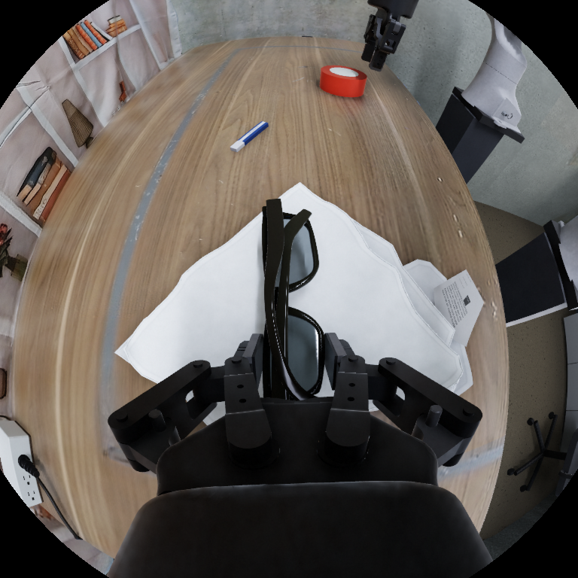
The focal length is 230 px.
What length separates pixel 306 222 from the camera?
6.80 inches

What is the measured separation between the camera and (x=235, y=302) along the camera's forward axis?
192mm

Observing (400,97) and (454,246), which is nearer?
(454,246)

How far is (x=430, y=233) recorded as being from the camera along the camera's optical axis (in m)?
0.232

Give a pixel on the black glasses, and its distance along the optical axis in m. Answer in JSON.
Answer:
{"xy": [297, 252], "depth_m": 0.172}

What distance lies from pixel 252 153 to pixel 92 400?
361 millimetres

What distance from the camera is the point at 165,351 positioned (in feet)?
0.593

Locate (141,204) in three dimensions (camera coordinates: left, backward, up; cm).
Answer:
(19.1, -25.0, 11.0)

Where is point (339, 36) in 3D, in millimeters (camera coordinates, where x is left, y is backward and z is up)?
(-203, -527, 1010)

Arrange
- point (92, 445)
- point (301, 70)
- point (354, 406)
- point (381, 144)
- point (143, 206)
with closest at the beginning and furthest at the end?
point (354, 406) → point (92, 445) → point (143, 206) → point (381, 144) → point (301, 70)

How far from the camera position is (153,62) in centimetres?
41.8

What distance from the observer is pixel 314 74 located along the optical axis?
1.220 feet

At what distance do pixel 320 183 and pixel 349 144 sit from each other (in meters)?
0.095

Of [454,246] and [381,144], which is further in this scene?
[381,144]

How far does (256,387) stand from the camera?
3.11 inches

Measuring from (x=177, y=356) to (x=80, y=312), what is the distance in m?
0.163

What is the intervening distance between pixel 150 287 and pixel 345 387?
0.712 ft

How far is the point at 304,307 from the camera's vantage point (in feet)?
0.631
